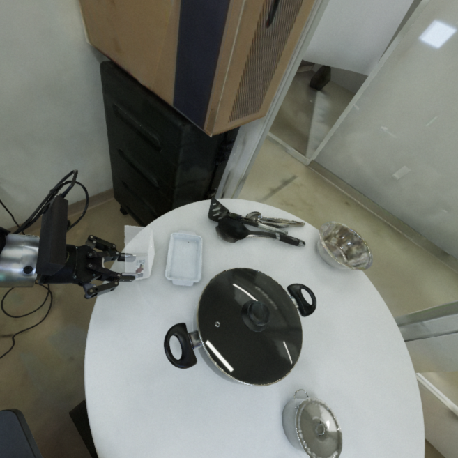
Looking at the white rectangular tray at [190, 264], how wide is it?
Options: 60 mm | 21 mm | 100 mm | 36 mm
100 mm
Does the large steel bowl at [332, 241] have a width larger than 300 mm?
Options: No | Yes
No
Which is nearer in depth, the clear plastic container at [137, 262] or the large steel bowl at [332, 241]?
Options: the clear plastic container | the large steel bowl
the clear plastic container
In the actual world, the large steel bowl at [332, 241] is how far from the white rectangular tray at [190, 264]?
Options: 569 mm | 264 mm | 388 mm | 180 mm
569 mm
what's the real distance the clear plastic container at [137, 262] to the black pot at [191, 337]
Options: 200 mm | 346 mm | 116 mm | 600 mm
200 mm
